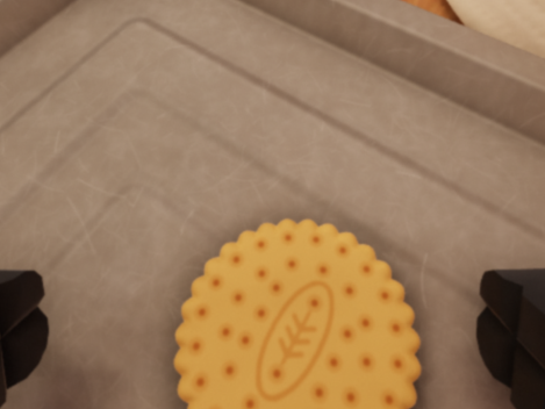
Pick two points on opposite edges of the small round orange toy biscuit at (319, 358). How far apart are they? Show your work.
Actual span ~ 4.5 cm
Endpoints: (176, 353), (419, 363)
Span in pixels = sqrt((419 - 176)**2 + (363 - 353)**2) = 243 px
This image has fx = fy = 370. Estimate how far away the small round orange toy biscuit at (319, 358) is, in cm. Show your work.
Depth = focal length * actual span / span in pixels = 370 * 4.5 / 243 = 6.9 cm
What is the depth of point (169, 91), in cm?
11.3
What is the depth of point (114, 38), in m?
0.124
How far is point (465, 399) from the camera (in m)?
0.076
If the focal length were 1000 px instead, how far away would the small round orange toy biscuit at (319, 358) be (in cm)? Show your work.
Depth = focal length * actual span / span in pixels = 1000 * 4.5 / 243 = 18.5 cm
